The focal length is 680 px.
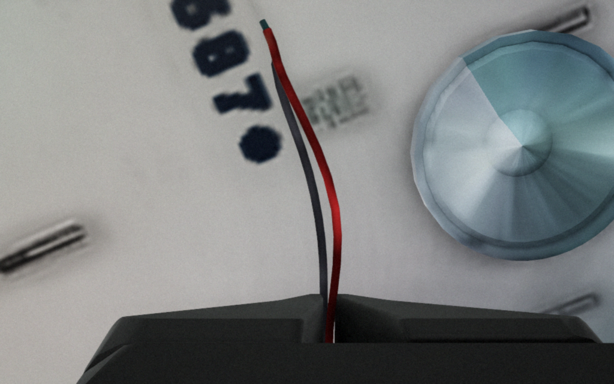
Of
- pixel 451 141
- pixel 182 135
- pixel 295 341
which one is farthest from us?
pixel 182 135

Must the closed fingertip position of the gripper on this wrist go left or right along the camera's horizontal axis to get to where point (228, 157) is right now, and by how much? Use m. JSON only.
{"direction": "left", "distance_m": 0.026}

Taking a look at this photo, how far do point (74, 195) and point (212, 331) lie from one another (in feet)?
0.449

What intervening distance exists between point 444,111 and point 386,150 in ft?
0.097

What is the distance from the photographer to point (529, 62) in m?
0.157

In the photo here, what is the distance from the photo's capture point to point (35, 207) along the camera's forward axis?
0.187 metres

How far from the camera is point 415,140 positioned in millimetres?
158

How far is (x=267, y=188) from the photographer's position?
18.7 centimetres

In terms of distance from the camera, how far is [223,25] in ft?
0.577

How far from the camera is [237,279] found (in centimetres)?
19.4

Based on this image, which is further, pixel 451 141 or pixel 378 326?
pixel 451 141

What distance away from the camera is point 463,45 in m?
0.178

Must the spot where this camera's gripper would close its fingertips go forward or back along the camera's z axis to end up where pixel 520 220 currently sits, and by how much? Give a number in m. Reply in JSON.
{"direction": "forward", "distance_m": 0.026}

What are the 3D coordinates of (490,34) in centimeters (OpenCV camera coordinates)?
(4.8, -4.1, 17.7)

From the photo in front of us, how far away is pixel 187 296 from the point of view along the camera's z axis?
0.195 metres

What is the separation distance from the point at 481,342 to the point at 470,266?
0.136m

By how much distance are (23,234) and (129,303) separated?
0.115ft

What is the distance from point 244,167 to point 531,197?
0.246ft

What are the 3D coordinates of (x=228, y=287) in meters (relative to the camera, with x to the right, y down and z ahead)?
(-0.022, 0.027, 0.194)

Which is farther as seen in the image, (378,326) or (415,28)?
(415,28)

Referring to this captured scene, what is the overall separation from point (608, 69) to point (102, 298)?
0.145 meters

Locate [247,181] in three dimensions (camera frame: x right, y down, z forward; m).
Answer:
(-0.016, -0.003, 0.186)

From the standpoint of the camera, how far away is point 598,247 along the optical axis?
19.3 centimetres

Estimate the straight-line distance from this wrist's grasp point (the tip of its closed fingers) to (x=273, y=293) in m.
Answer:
0.056

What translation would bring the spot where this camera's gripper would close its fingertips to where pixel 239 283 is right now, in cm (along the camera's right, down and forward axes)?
(-2.4, -0.1, 5.3)

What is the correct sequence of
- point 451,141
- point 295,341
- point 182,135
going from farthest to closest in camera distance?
point 182,135 → point 451,141 → point 295,341

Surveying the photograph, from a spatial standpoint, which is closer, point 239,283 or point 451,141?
point 451,141
